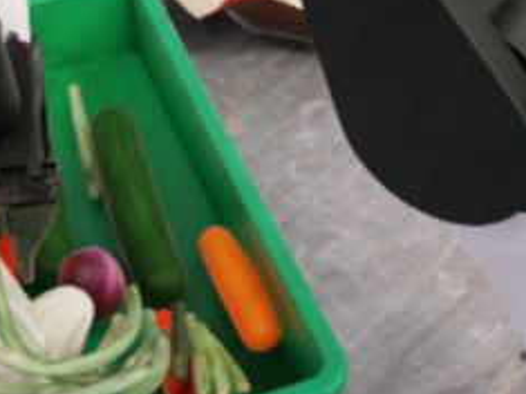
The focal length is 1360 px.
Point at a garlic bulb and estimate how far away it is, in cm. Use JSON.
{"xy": [72, 307], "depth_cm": 70.5}
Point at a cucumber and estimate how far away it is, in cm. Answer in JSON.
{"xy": [144, 267], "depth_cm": 76.7}
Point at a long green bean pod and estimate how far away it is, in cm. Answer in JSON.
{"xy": [86, 162], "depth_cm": 84.7}
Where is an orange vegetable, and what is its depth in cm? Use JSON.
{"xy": [218, 260], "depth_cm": 76.0}
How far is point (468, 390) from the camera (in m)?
0.74
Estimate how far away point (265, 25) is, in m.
0.91
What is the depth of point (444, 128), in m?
0.36
